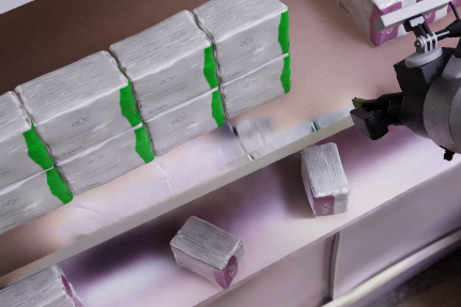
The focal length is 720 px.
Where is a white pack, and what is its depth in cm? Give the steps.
Position in the image: (177, 55)
Opposite edges: (130, 82), (211, 43)
Apparent span = sqrt((211 - 130)^2 + (82 - 43)^2) = 90 px
Actual span ≈ 9.7 cm
Depth = focal length * actual span / apparent span = 720 * 9.7 / 90 = 77.6 cm
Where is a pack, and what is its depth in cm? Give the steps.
Position in the image: (200, 238)
Opposite edges: (176, 233), (240, 268)
Apparent span = sqrt((240 - 176)^2 + (268 - 233)^2) = 73 px
Actual span ≈ 11.8 cm
Depth = focal length * actual span / apparent span = 720 * 11.8 / 73 = 116.4 cm
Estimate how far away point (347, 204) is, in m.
1.20
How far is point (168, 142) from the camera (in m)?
0.87
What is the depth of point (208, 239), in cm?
112.0
